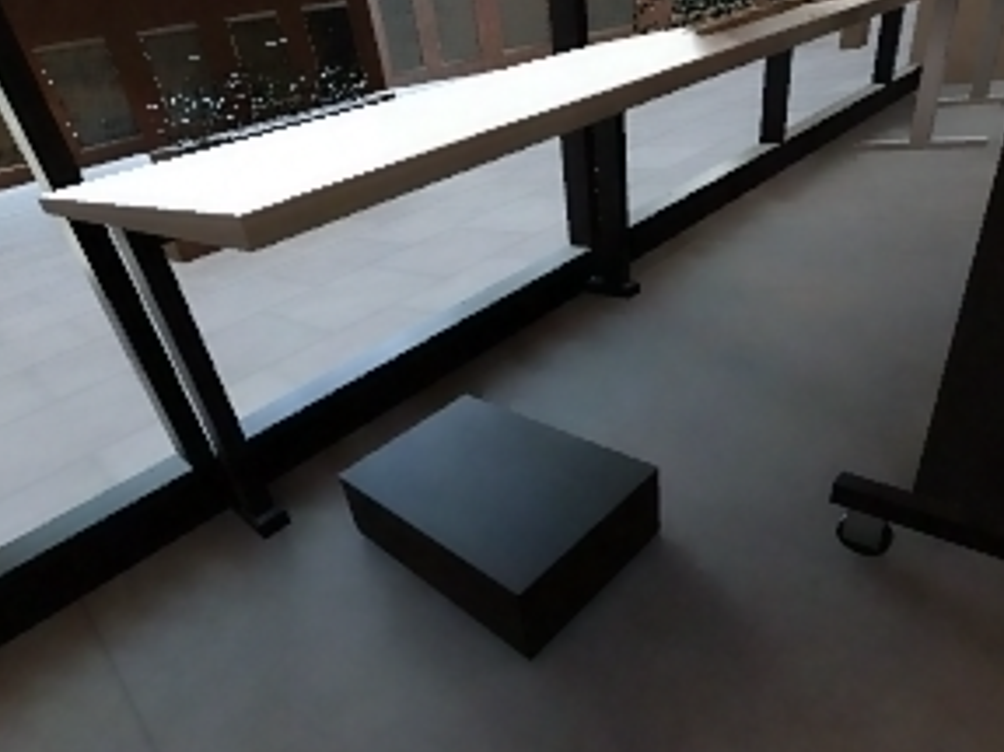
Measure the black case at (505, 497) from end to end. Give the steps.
Actual size: about 50.3 cm
Edge pixels: (413, 427), (611, 578)
Size in pixels = sqrt((611 - 413)^2 + (578 - 427)^2) = 249 px
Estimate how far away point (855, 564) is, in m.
0.967
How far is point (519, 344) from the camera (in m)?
1.892
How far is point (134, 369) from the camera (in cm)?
129.7
